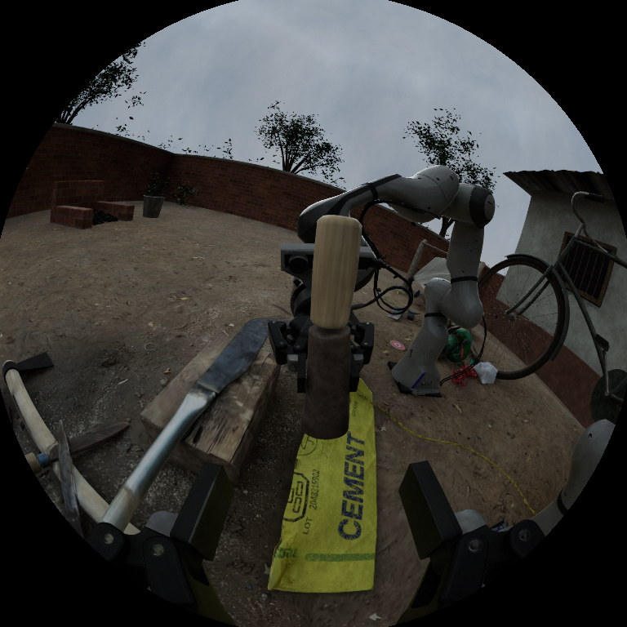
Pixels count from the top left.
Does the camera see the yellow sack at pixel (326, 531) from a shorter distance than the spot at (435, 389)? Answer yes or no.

yes

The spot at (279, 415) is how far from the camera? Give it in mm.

Around 472 millimetres.

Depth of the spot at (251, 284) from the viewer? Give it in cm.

114.7 centimetres or so.

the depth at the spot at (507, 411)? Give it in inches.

Looks like 26.0 inches.

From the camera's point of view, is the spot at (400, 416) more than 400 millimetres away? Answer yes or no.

yes

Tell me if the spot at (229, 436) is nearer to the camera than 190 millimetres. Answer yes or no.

no

